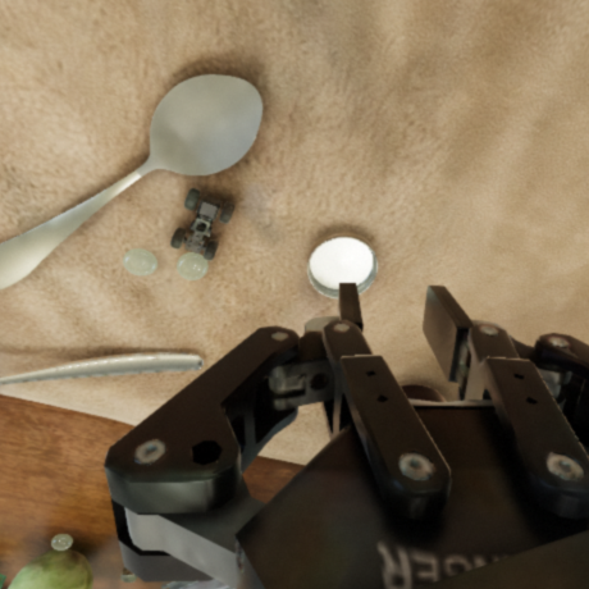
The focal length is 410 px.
<question>How much distance lies between the green ball seen at (46, 588) and the metal spoon seen at (225, 124), point to point? Roughly is fine.</question>
<answer>40 cm.</answer>
<question>I'd like the distance from the camera to the metal jar lid seen at (346, 254). Roughly is fine.</question>
<answer>25 cm.</answer>
<question>What distance is there between the metal jar lid seen at (346, 254) and the spot at (575, 466)? Roughly is fine.</question>
<answer>19 cm.</answer>
